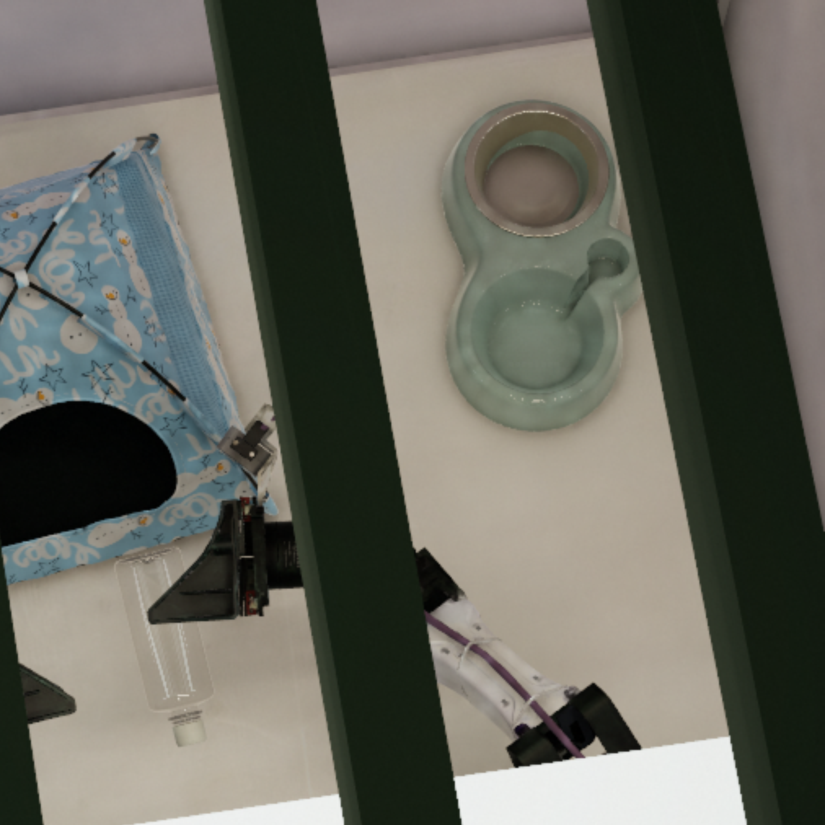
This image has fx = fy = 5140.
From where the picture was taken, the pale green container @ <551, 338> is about 4.7m away.
